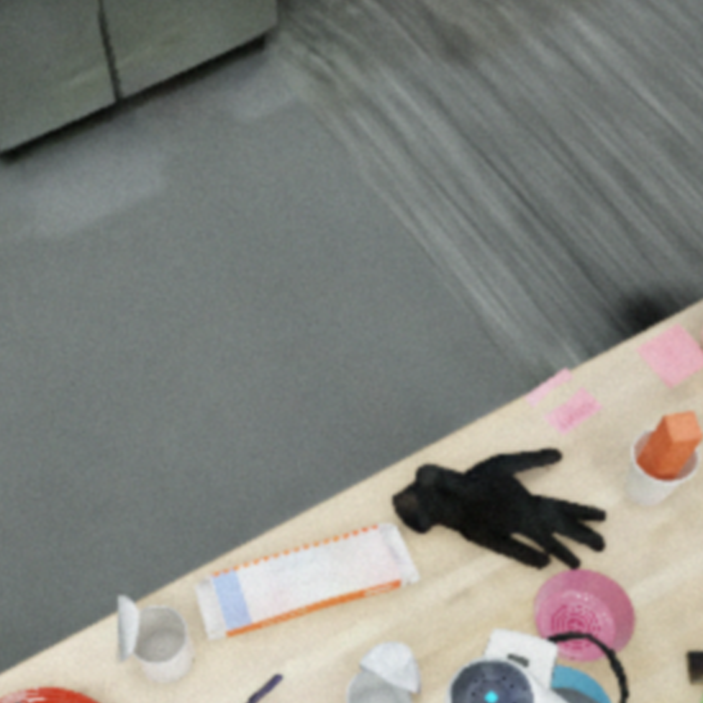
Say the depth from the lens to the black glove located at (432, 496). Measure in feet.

4.7 ft

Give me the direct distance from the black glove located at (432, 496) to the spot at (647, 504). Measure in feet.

0.9 ft

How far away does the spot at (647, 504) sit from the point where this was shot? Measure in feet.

4.7 ft

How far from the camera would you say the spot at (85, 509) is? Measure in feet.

8.2 ft

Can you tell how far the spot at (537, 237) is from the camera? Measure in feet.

9.9 ft

